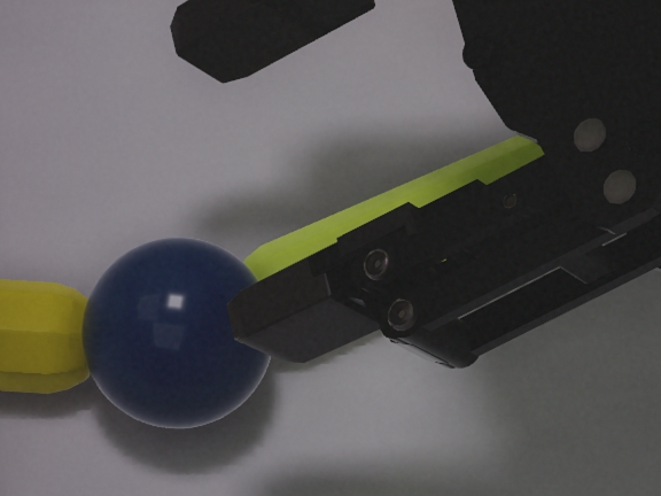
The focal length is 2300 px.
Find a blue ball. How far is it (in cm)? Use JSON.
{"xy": [135, 307], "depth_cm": 39.4}
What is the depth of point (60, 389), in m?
0.412
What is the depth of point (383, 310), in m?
0.354
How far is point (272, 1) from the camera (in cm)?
39.0
